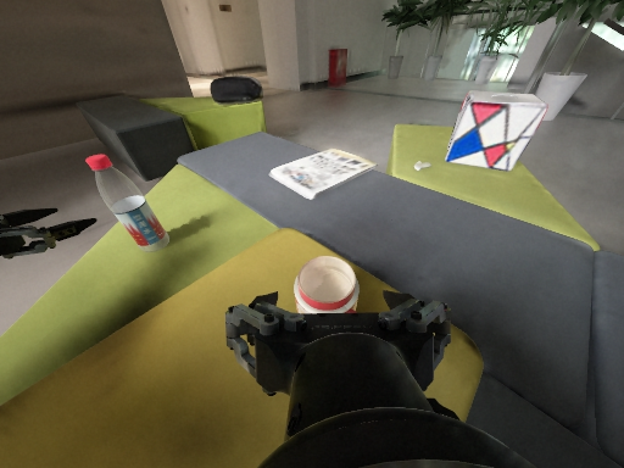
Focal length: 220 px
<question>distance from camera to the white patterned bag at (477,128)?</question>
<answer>29.2 in</answer>
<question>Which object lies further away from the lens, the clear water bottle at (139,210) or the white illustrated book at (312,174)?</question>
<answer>the white illustrated book</answer>
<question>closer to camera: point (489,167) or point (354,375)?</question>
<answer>point (354,375)</answer>
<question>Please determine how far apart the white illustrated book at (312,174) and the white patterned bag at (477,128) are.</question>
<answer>22.7 in</answer>
